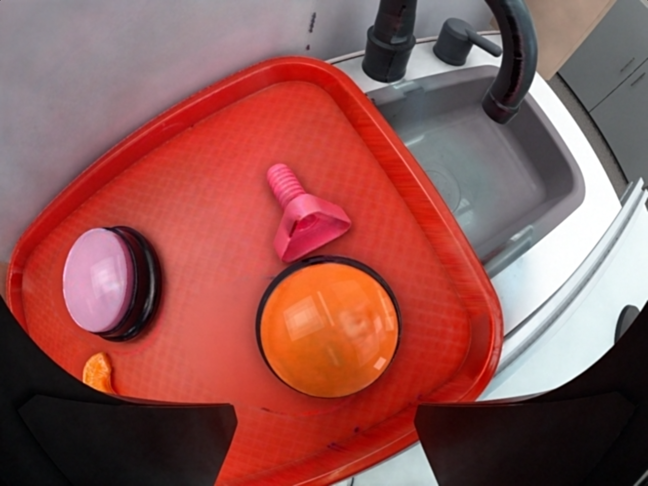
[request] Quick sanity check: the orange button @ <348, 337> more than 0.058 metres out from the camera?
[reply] yes
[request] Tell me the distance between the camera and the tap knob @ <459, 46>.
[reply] roughly 0.198 metres
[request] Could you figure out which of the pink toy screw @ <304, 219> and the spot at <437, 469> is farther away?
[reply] the pink toy screw @ <304, 219>
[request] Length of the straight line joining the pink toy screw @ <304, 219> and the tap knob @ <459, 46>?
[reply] roughly 0.226 metres
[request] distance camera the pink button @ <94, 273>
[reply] roughly 0.134 metres
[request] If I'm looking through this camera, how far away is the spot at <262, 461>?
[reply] roughly 0.146 metres
